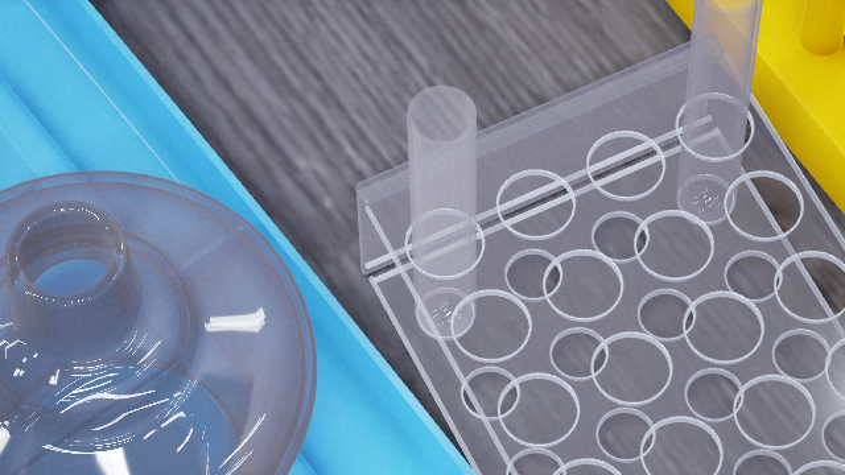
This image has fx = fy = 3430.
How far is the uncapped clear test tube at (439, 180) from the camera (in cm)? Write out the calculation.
Actual size ≈ 1.2 cm
Opposite edges: (409, 180), (476, 180)
Apparent size = 476 - 409 = 67 px
Depth = focal length * actual size / apparent size = 3430 * 1.2 / 67 = 61.4 cm
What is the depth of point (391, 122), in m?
0.677
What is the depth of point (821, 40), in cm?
66.3
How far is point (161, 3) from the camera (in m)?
0.691
